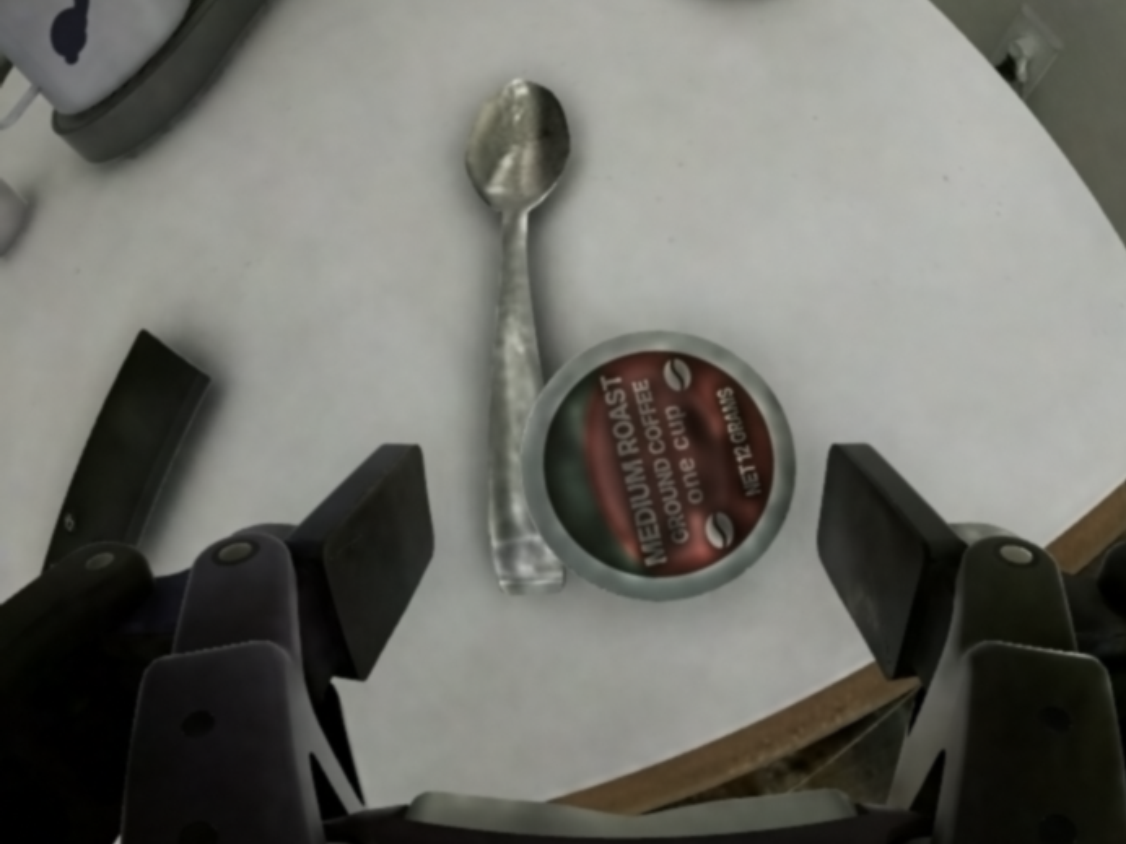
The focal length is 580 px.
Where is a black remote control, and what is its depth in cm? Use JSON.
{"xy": [144, 456], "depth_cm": 13.2}
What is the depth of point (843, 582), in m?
0.084
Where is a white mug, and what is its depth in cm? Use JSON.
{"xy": [83, 33], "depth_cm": 12.4}
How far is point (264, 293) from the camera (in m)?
0.162
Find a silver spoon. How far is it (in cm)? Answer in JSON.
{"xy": [501, 171], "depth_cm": 17.0}
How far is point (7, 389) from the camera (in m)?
0.154
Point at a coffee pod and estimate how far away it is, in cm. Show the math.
Position in the image: (693, 491)
Opposite edges: (520, 465), (796, 465)
Apparent size = 796 − 520 = 276 px
Physical size ≈ 4.9 cm
Depth = focal length × physical size ÷ apparent size = 580 × 4.9 ÷ 276 = 10.3 cm
